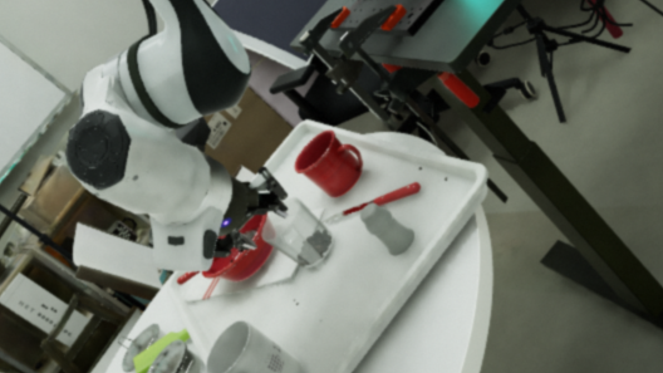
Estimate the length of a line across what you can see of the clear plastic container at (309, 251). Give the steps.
Real size ≈ 7.4 cm
Edges: (282, 253), (317, 217)
Apparent size = √((317 − 282)² + (253 − 217)²) = 50 px
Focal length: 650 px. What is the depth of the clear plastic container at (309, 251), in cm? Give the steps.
Depth = focal length × real size ÷ apparent size = 650 × 7.4 ÷ 50 = 96.2 cm
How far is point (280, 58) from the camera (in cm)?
214.8
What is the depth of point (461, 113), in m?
1.10
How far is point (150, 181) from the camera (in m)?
0.60
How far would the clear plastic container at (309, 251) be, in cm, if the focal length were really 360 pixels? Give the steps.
Depth = focal length × real size ÷ apparent size = 360 × 7.4 ÷ 50 = 53.3 cm
